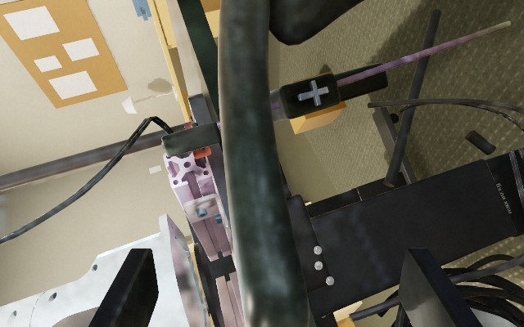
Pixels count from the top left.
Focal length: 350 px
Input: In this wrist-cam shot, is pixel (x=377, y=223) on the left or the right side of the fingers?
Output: right
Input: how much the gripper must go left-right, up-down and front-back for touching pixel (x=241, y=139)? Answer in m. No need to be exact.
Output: left 0.01, up 0.04, forward 0.02
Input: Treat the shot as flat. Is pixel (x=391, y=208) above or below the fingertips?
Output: Above
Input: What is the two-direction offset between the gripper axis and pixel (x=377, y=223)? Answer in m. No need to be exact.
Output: right 0.10, down 0.09
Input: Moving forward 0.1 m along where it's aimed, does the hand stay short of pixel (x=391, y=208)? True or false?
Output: True
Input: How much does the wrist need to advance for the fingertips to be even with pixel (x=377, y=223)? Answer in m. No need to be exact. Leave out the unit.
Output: 0.16
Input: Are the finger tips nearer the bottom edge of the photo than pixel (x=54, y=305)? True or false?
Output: False
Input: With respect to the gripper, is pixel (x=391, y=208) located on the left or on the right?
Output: right
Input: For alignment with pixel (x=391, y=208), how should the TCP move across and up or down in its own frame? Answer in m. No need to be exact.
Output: right 0.11, down 0.08
